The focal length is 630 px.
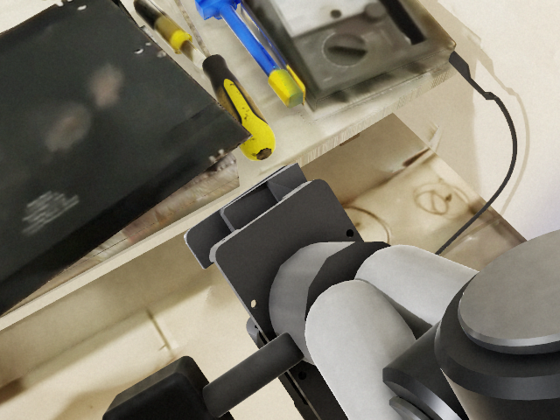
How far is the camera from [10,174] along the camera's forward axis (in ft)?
1.664

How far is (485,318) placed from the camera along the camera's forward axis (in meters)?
0.142

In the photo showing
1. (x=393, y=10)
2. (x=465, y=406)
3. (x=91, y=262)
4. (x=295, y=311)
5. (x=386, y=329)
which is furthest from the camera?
(x=393, y=10)

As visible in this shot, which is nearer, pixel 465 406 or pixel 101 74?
pixel 465 406

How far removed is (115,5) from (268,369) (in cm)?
45.1

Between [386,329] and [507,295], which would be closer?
[507,295]

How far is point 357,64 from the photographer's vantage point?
22.65 inches

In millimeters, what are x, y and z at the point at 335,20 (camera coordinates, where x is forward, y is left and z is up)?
(606, -53, 181)

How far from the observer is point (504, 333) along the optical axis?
0.134 m

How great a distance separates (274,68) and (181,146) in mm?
130

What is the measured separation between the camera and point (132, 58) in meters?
0.565

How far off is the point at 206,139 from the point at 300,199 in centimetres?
24.4

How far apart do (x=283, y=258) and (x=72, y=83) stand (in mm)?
347

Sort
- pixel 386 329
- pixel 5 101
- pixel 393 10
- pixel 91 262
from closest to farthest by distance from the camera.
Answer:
pixel 386 329, pixel 91 262, pixel 5 101, pixel 393 10

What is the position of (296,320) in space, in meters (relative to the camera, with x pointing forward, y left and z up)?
(0.253, -0.006, -0.044)

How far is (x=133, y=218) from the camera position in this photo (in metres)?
0.487

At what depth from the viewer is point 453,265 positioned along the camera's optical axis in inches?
9.20

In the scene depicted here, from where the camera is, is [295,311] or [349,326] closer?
[349,326]

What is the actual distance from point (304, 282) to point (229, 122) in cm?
30.0

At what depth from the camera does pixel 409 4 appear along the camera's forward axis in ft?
2.027

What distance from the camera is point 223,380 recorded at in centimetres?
26.1

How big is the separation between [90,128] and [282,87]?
0.173 meters

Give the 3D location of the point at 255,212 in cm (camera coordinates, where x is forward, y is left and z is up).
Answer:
(31.0, 1.2, -0.1)
